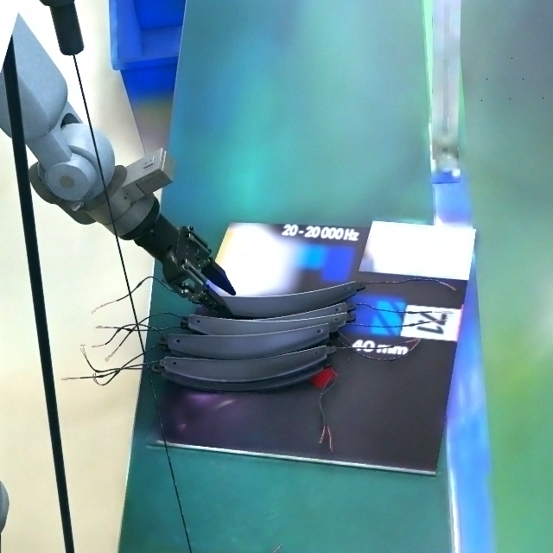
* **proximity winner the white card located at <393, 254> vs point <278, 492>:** point <278, 492>
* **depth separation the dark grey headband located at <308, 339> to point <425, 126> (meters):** 0.41
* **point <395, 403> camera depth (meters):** 2.05
